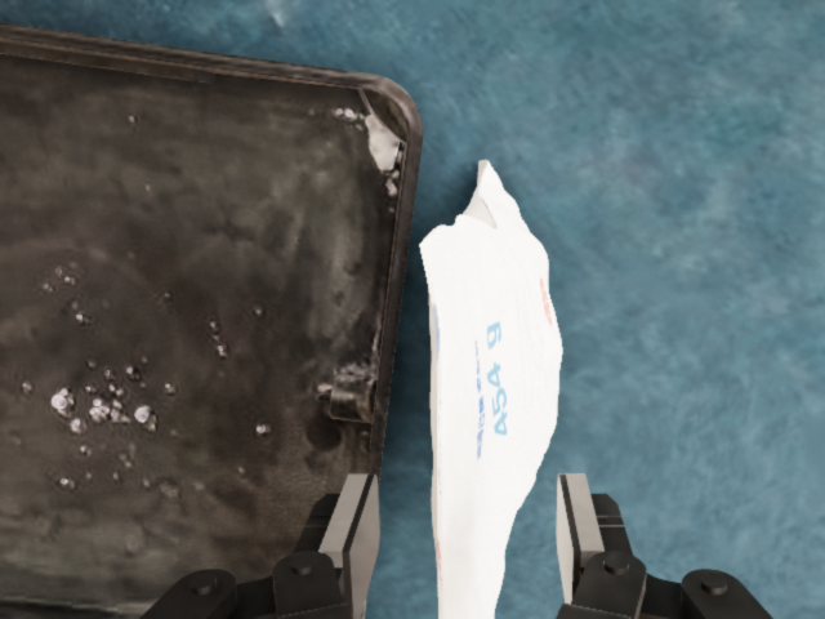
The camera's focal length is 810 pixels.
How far are the fingers' ends from the white sugar bag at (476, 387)? (Unit: cm) Answer in a sentence.
It's 4.0 cm.

Gripper needs to go left or right to reach pixel (227, 45)? Tell me briefly.
Looks like left.

Before approaching pixel (775, 192), how far must I move horizontally and vertically to be lined up? (Unit: cm) Tell me briefly.
Roughly 12.7 cm to the right and 5.7 cm up.

sideways offset pixel (797, 378) vs gripper
(Unit: cm) Tell me briefly.
Close to 14.6 cm to the right.

In the wrist image, what vertical offset does pixel (227, 45) have from the end effector's pointing axis? (Unit: cm) Tell me briefly.
Just 11.6 cm up.

